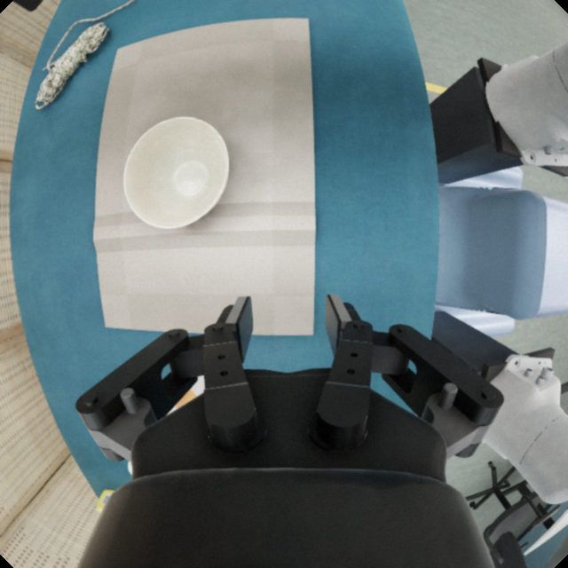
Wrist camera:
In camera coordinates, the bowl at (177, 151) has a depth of 27.6 cm.
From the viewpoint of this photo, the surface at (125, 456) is 6.1 cm away.
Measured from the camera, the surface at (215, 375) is 7.4 cm away.
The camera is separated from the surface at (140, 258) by 31.5 cm.
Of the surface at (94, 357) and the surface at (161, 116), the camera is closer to the surface at (161, 116).
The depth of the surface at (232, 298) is 32.2 cm.
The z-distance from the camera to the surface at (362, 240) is 30.9 cm.
